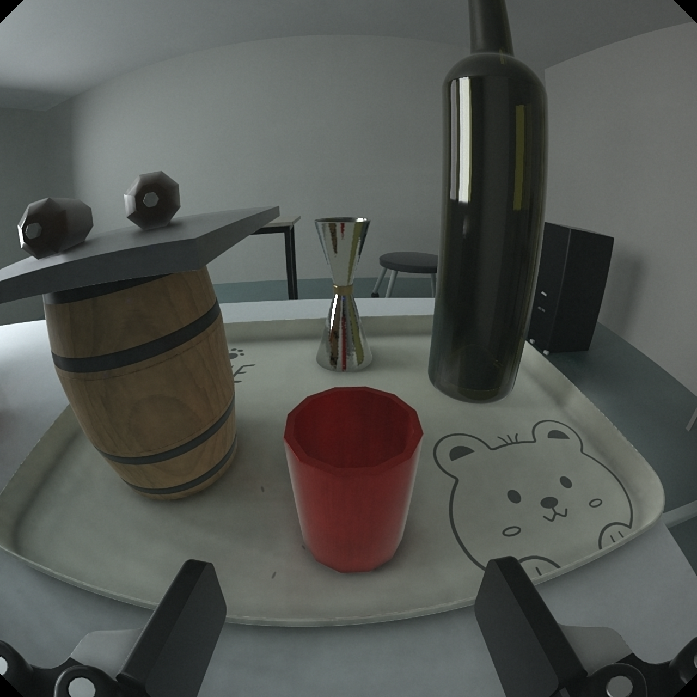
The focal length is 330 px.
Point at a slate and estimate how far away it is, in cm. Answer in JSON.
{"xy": [35, 277], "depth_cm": 5.4}
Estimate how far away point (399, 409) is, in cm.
11.3
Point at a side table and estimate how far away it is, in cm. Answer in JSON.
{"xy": [279, 227], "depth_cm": 168.8}
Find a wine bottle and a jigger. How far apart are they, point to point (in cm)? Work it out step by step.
Wine bottle: pixel (494, 239), depth ≈ 16.6 cm
Jigger: pixel (341, 321), depth ≈ 25.1 cm
Offset across the image ≈ 9.6 cm
Depth offset = 25.1 - 16.6 = 8.5 cm
Total distance = √(offset across the image² + depth offset²) = √(9.6² + 8.5²) = 12.8 cm
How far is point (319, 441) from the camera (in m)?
0.13
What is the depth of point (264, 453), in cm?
18.0
